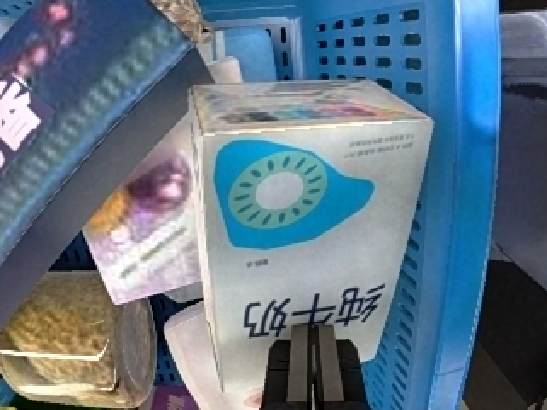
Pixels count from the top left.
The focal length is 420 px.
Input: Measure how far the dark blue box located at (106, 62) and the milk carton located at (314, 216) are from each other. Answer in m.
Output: 0.073 m
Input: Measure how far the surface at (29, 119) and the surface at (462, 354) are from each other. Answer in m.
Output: 0.162 m
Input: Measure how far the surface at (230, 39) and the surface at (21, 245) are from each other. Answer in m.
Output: 0.120 m
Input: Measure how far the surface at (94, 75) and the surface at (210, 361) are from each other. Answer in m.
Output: 0.130 m
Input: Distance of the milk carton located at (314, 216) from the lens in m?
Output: 0.112 m
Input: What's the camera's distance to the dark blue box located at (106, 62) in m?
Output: 0.106 m
